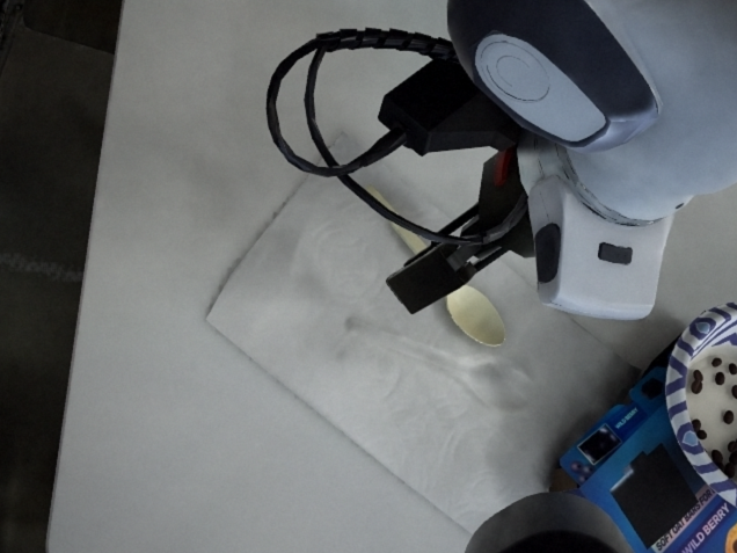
Is the zigzag patterned bowl at pixel x=725, y=343 less than 200 centimeters from the camera? Reply YES or NO. Answer: YES
From where this photo was taken, how far away is the point at x=262, y=430? In centimeters, please. Answer: 79.8 centimeters
Tell me how far into the scene the cream plastic spoon at pixel x=480, y=320 sits, measured from the camera. In centimeters, please. Answer: 87.6 centimeters
Depth to the point at x=732, y=327, please. In centimeters, please. Answer: 88.1 centimeters
Depth-wise, the point at x=188, y=220 or the point at x=601, y=169: which comes first? Answer: the point at x=601, y=169
Range to the point at x=16, y=532? In centimeters, please. Answer: 143.2 centimeters
